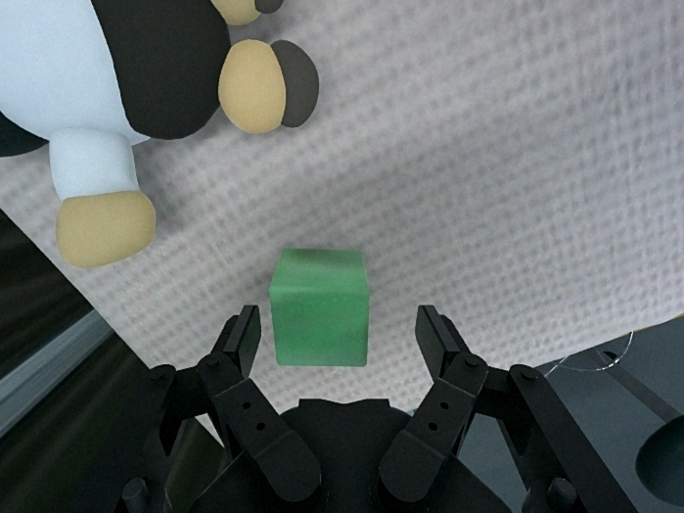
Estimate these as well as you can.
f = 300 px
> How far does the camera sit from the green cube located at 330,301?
6.2 in.
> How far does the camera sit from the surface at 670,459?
26.1 in.
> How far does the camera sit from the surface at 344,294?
6.1 in.
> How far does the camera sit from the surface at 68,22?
3.7 in.
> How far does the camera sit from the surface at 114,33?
4.0 in.
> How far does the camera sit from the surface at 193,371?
4.5 in.
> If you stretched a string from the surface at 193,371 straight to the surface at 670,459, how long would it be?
39.4 in.
